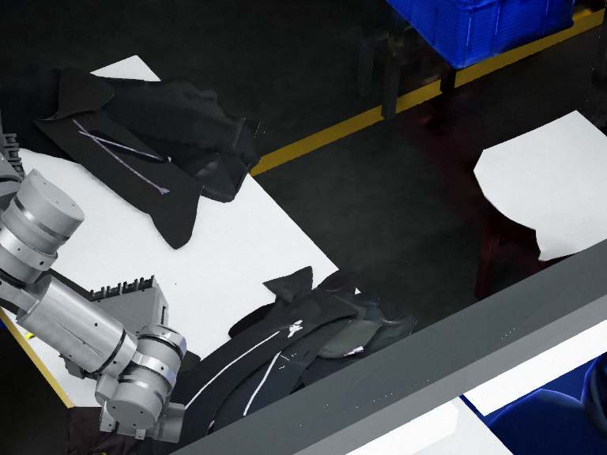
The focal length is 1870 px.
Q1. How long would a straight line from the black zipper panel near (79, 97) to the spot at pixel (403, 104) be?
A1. Around 1.40 meters.

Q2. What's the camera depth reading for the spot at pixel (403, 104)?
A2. Around 4.84 meters.

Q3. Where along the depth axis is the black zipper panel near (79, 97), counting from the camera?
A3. Around 3.62 meters.

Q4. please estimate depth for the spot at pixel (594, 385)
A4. Around 3.40 meters.

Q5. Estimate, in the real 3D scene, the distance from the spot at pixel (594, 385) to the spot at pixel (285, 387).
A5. Around 0.65 meters.

